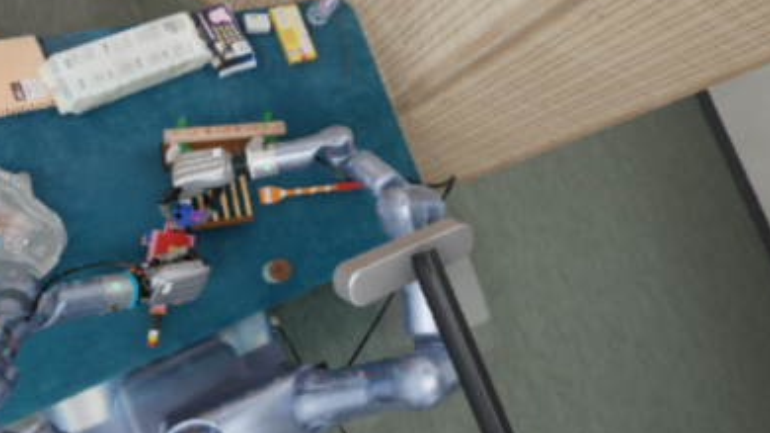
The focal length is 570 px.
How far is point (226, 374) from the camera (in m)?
1.379
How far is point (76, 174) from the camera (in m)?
1.162
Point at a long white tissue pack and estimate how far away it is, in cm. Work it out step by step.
Location: (74, 87)
Endpoints: (49, 90), (199, 34)
Apparent size = √((199 − 49)² + (90 − 34)²) = 160 px
Real size ≈ 35.0 cm
Depth = focal length × real size ÷ apparent size = 570 × 35.0 ÷ 160 = 124.7 cm
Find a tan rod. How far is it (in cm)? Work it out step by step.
Location: (192, 133)
Endpoints: (164, 137), (286, 128)
Apparent size = √((286 − 164)² + (137 − 128)²) = 122 px
Real size ≈ 24.9 cm
Depth = focal length × real size ÷ apparent size = 570 × 24.9 ÷ 122 = 116.3 cm
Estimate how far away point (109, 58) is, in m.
1.184
